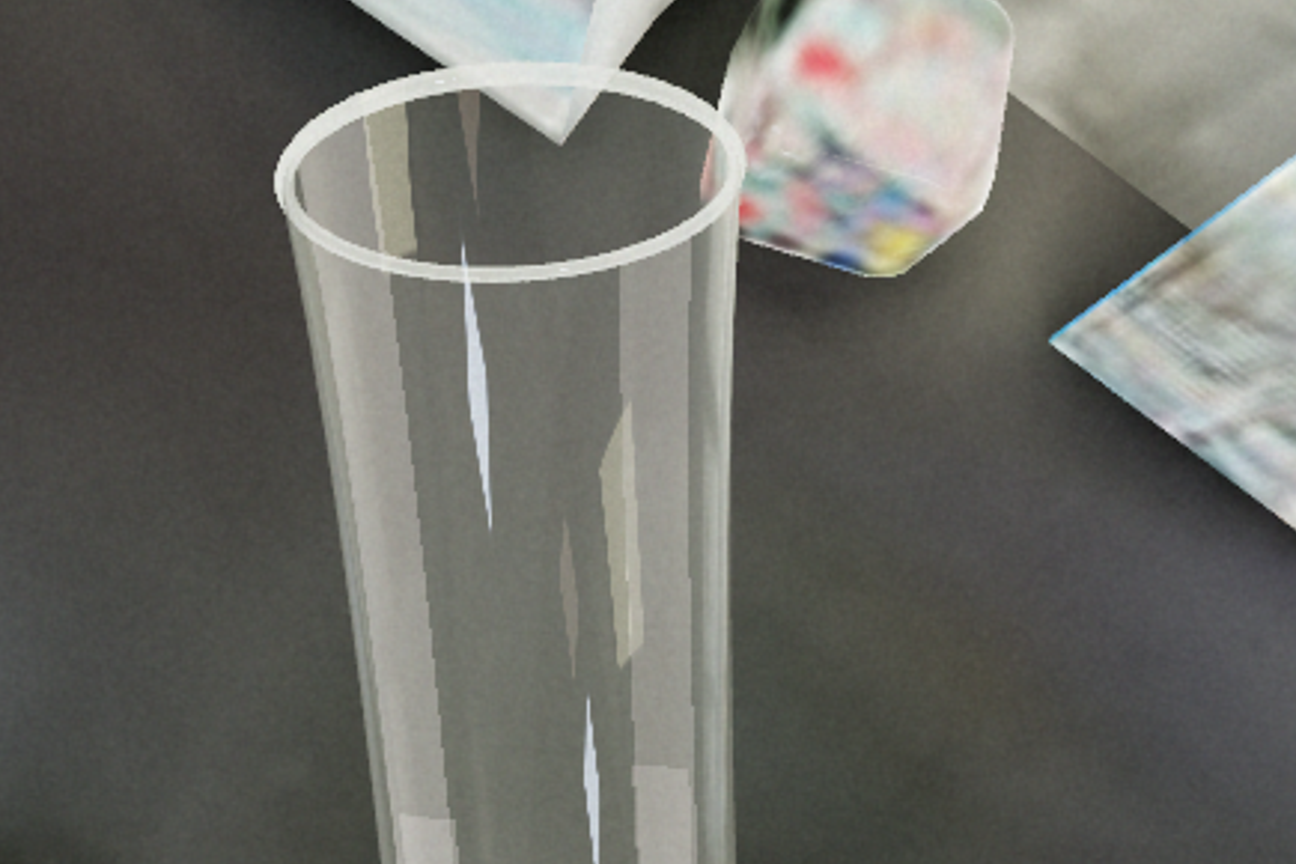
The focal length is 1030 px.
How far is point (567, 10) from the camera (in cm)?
16.6
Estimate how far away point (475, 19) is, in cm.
18.6
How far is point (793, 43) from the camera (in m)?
0.181
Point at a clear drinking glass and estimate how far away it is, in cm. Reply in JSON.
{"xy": [502, 737], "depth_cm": 8.0}
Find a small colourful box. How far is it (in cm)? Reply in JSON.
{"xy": [862, 156], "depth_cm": 17.9}
